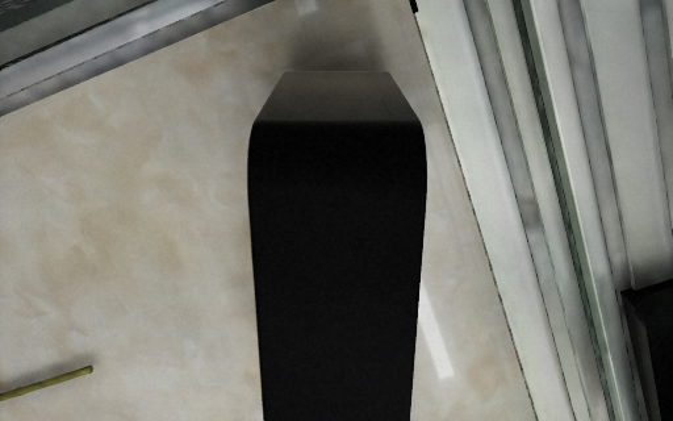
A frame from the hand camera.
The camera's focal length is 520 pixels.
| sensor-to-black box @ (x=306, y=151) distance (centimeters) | 12 |
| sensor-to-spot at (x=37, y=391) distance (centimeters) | 28 |
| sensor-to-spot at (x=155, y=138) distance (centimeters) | 22 |
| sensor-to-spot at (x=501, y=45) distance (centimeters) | 23 |
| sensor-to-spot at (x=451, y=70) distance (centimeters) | 23 |
